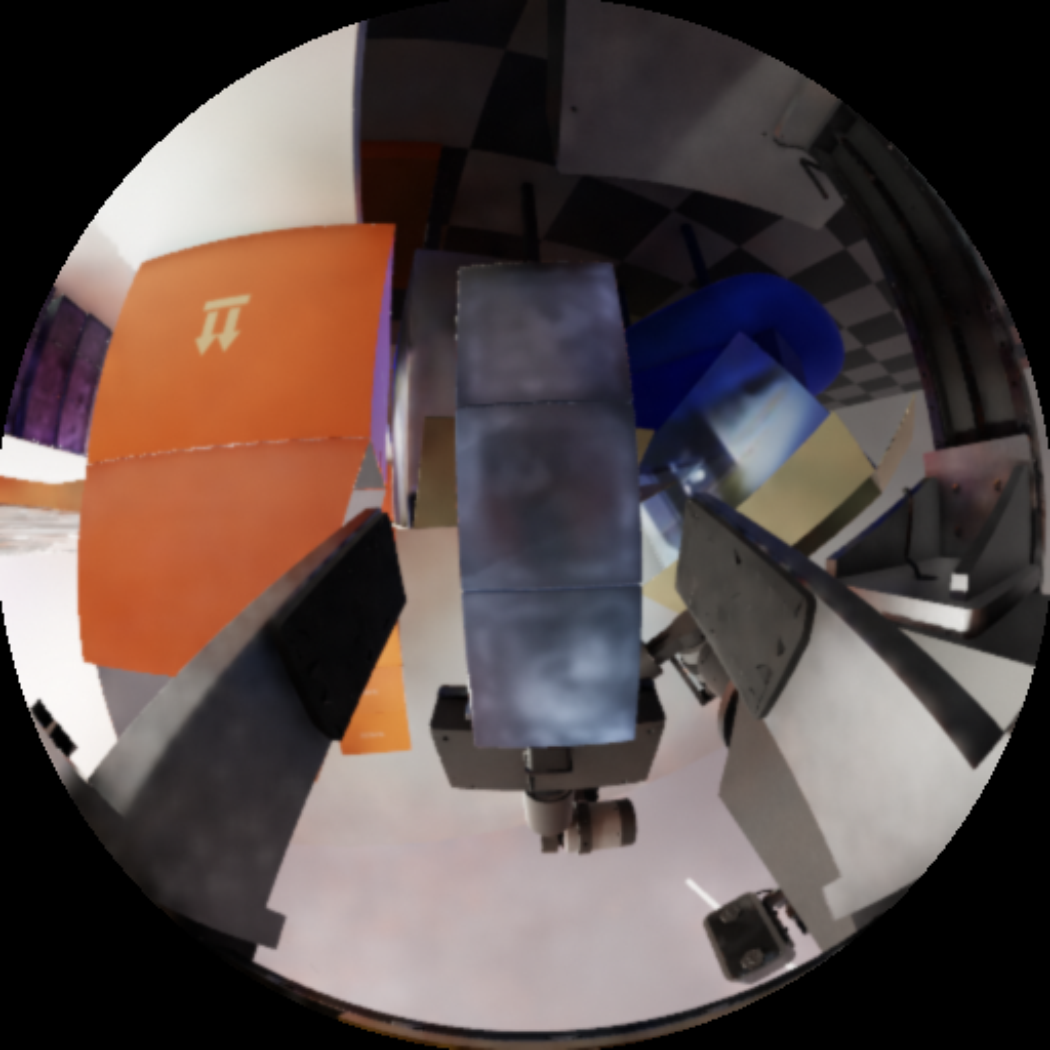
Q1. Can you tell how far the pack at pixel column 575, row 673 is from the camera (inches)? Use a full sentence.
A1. The pack at pixel column 575, row 673 is at a depth of 3 inches.

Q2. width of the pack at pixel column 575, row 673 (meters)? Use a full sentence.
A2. Edge to edge, the pack at pixel column 575, row 673 spans 0.04 meters.

